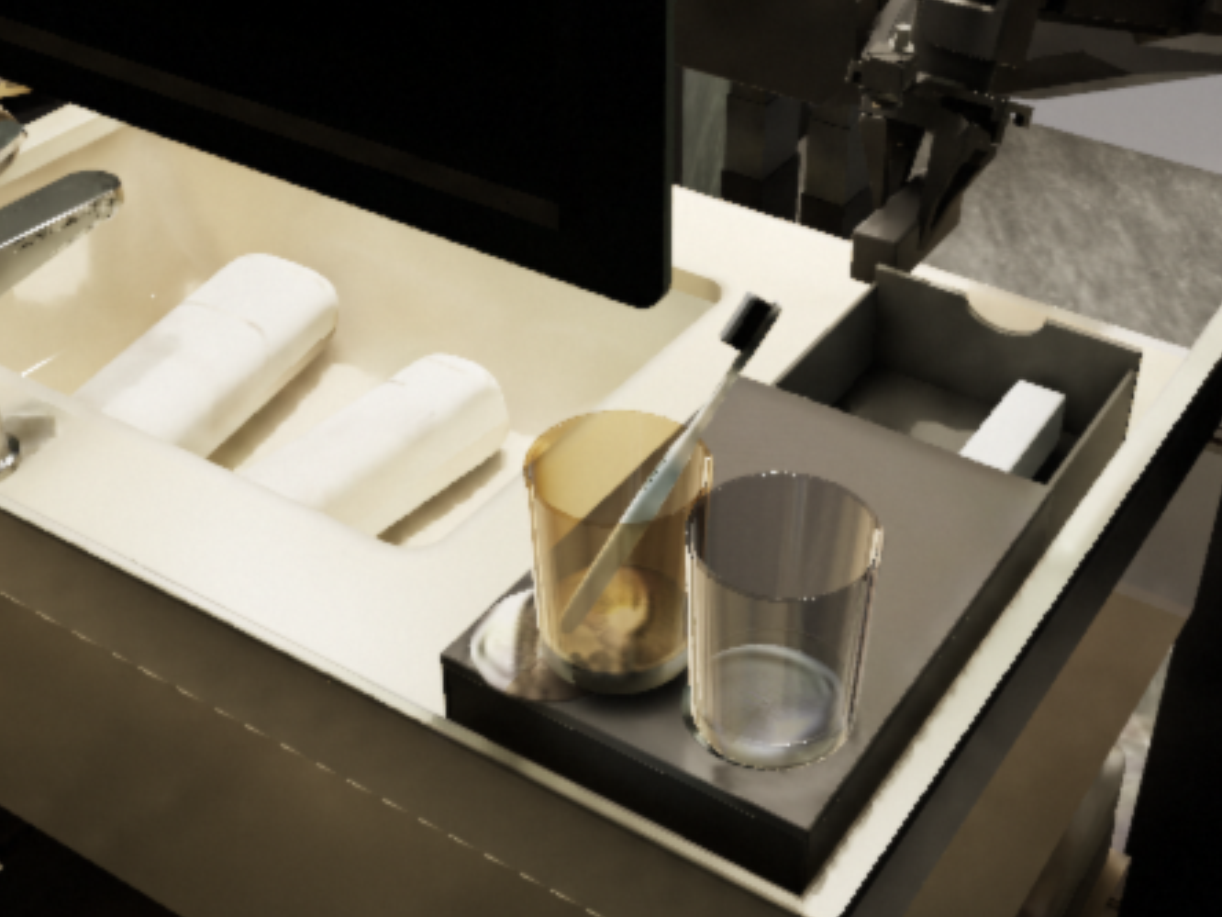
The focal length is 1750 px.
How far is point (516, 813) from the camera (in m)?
0.737
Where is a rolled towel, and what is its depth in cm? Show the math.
Location: (257, 326)
Edges: (174, 308), (258, 409)
Size in the image = √((258 - 174)² + (409 - 308)²) = 131 px
Physical size ≈ 9.6 cm
Depth = focal length × physical size / size in the image = 1750 × 9.6 / 131 = 128.2 cm
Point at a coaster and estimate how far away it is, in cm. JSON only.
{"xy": [507, 634], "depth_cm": 75.2}
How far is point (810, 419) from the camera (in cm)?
89.0
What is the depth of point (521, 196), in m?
0.570
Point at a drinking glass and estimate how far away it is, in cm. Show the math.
Location: (794, 670)
Edges: (784, 470), (784, 767)
Size in the image = 767 - 470 = 297 px
Physical size ≈ 11.7 cm
Depth = focal length × physical size / size in the image = 1750 × 11.7 / 297 = 68.9 cm
